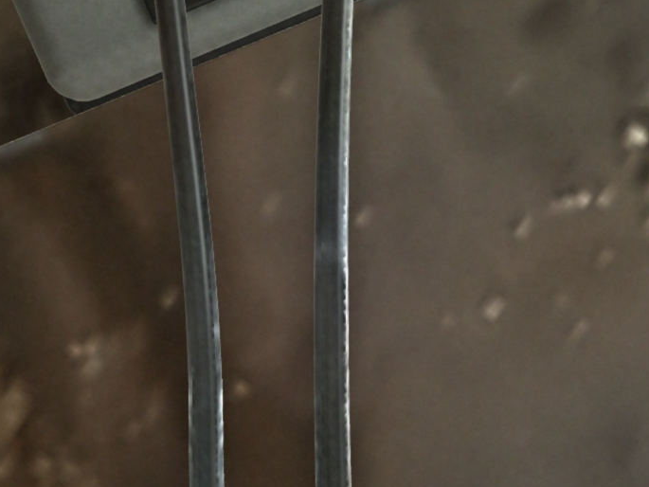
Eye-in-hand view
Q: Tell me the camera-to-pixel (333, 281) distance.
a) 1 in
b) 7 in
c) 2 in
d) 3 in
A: b
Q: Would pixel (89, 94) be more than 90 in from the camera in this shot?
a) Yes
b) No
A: b
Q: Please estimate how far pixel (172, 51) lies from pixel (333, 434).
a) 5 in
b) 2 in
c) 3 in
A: c
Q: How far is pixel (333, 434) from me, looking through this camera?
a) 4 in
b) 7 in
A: b
